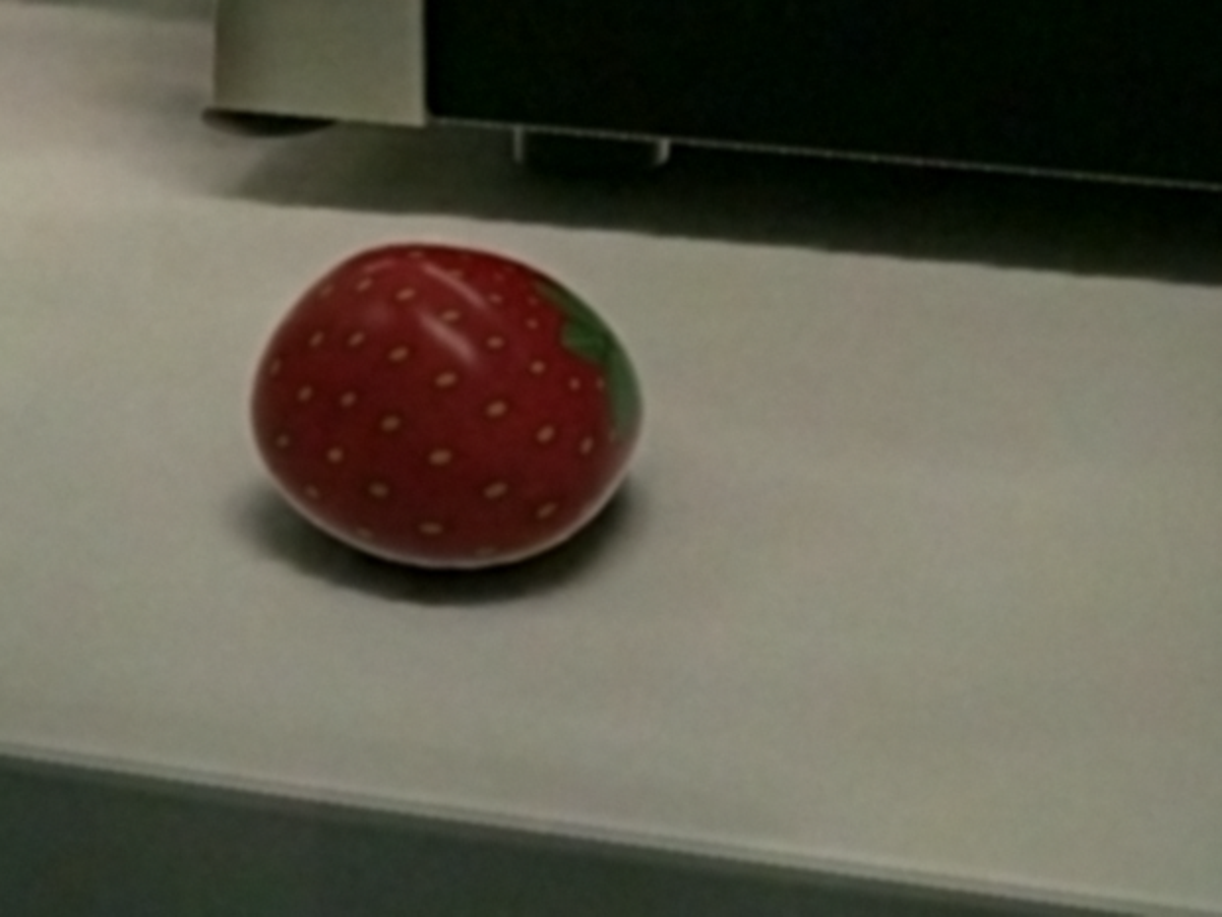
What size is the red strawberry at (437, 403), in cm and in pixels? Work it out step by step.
Real span ≈ 4.4 cm
Edge pixels: (277, 323), (613, 491)
Span in the image = √((613 - 277)² + (491 - 323)²) = 376 px
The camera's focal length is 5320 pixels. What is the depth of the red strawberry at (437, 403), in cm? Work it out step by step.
Distance from the camera = focal length × real span / span in the image = 5320 × 4.4 / 376 = 62.3 cm
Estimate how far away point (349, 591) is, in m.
0.62
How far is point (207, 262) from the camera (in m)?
0.72
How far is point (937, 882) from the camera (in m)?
0.55
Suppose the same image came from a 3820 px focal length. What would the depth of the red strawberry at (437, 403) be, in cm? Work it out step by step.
Distance from the camera = focal length × real span / span in the image = 3820 × 4.4 / 376 = 44.7 cm
